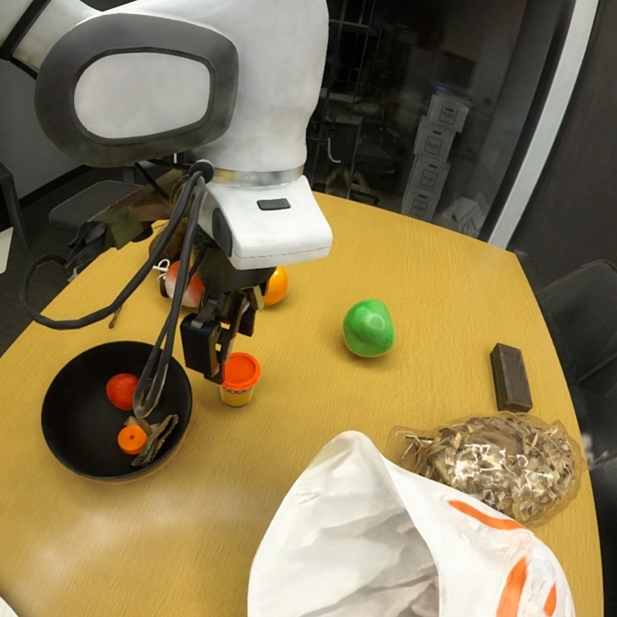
What's the distance to pixel (480, 344) from the camera position? Answer: 585 mm
Checking: how far is pixel (197, 37) from my camera right now? Answer: 137 mm
What's the as-the-crow-flies distance from pixel (405, 293) to the green fruit at (373, 327)? Answer: 216 mm
How far does pixel (25, 388) lie from the point of view of this shot? Answer: 372 mm
Is the green fruit at (373, 327) or is pixel (342, 527) the farther one from the camera? Answer: The green fruit at (373, 327)
Give the depth of pixel (405, 293) relative to the camera. Answer: 658 mm
Camera distance of pixel (218, 438)? Answer: 385 mm
So how far away from us is pixel (121, 35) in this picture? Answer: 117 mm
